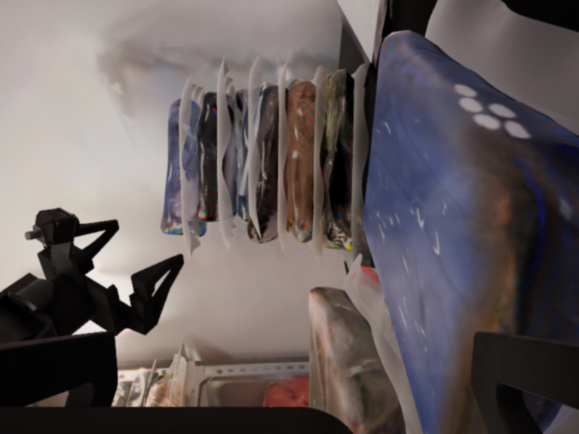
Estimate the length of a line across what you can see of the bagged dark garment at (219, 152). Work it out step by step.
Actual size: about 4.8 cm
Endpoints: (196, 152), (238, 153)
Size in pixels = sqrt((238 - 196)^2 + (153 - 152)^2) = 42 px
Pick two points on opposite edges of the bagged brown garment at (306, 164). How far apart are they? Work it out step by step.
Actual size: about 17.3 cm
Endpoints: (306, 242), (307, 80)
Size in pixels = sqrt((307 - 306)^2 + (242 - 80)^2) = 162 px
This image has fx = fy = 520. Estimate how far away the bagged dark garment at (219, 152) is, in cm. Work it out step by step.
Depth = focal length * actual size / size in pixels = 520 * 4.8 / 42 = 59.4 cm
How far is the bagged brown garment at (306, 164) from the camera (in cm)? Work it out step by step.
Depth = focal length * actual size / size in pixels = 520 * 17.3 / 162 = 55.5 cm
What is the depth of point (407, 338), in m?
0.267
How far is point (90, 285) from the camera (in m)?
0.495
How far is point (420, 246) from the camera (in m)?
0.250
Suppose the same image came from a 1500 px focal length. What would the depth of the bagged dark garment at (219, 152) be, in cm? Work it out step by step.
Depth = focal length * actual size / size in pixels = 1500 * 4.8 / 42 = 171.4 cm
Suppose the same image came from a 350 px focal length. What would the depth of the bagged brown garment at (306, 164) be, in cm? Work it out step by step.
Depth = focal length * actual size / size in pixels = 350 * 17.3 / 162 = 37.4 cm
